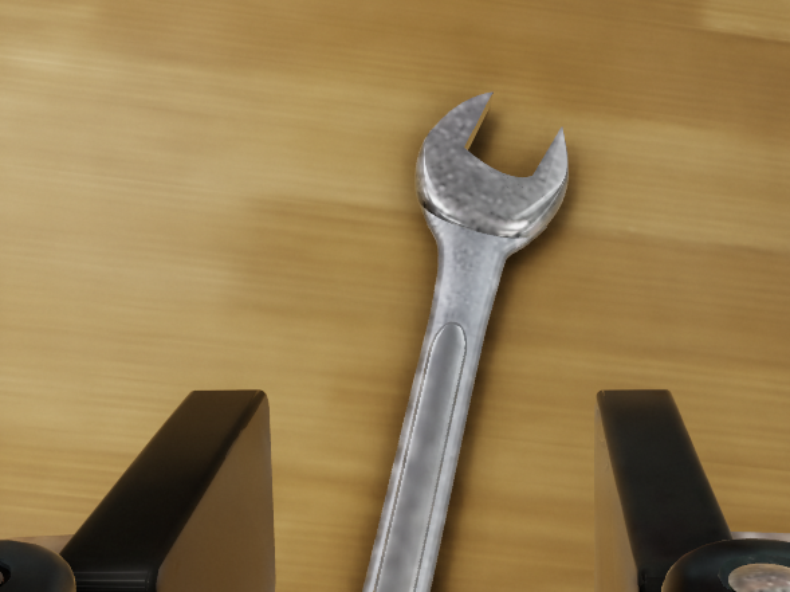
Relative to the jaws, the side-to-side position of the spot at pixel (x=699, y=404) is 4.3cm right.
The off-center distance of the spot at pixel (x=23, y=414) from the gripper centerline is 7.8cm left.
The wrench at pixel (x=471, y=191) sits 12.0cm from the gripper's fingertips.
